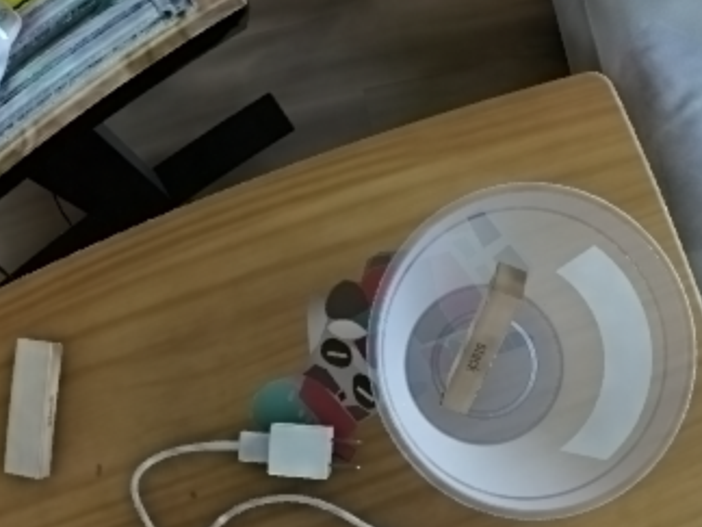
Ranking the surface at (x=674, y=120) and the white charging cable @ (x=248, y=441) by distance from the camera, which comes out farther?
The surface at (x=674, y=120)

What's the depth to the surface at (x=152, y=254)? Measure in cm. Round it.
About 38 cm

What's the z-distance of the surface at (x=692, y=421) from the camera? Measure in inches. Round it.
About 14 in

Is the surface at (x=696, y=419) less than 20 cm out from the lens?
No

